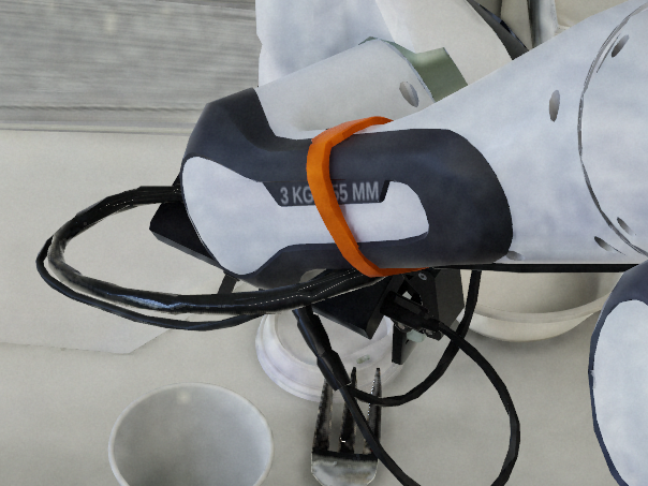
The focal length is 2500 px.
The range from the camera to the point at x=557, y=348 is 1.5 m.
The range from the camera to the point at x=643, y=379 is 0.8 m.
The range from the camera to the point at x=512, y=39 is 1.2 m.
